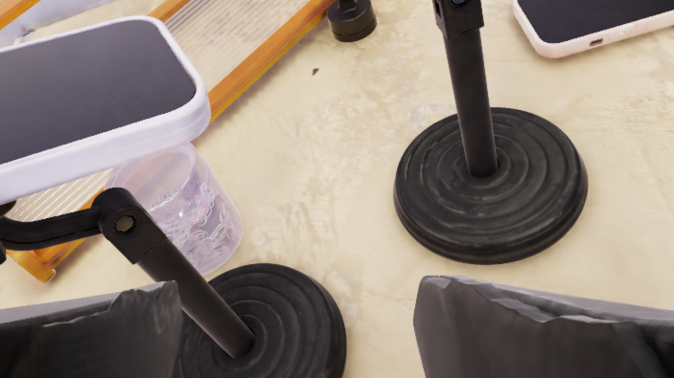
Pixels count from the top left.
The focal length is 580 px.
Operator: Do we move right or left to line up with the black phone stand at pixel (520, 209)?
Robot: right
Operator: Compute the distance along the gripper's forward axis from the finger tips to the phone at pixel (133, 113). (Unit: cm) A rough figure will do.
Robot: 6
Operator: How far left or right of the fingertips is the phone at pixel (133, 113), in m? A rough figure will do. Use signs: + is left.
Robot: +0.05
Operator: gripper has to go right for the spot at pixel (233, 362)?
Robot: No.
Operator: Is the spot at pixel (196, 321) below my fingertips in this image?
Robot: Yes.
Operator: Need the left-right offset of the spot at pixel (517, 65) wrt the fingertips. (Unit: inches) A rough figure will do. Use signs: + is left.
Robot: -6
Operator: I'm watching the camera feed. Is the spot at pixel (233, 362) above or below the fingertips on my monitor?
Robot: Below.
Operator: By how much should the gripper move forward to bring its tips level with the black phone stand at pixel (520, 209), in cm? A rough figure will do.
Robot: 17
